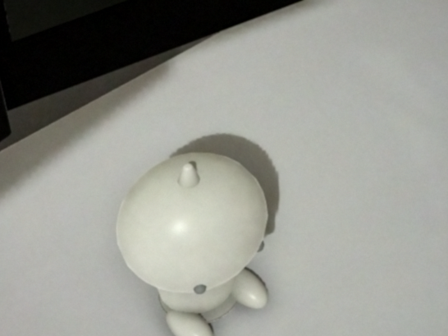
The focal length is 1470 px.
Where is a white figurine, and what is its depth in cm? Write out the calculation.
Position in the image: (191, 219)
Endpoints: (145, 281), (265, 200)
Apparent span = √((265 - 145)² + (281 - 200)²) = 145 px
True span ≈ 4.6 cm
Depth = focal length · true span / apparent span = 1470 · 4.6 / 145 = 46.6 cm
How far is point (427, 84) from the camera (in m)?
0.566
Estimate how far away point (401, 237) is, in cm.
52.3
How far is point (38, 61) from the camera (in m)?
0.305
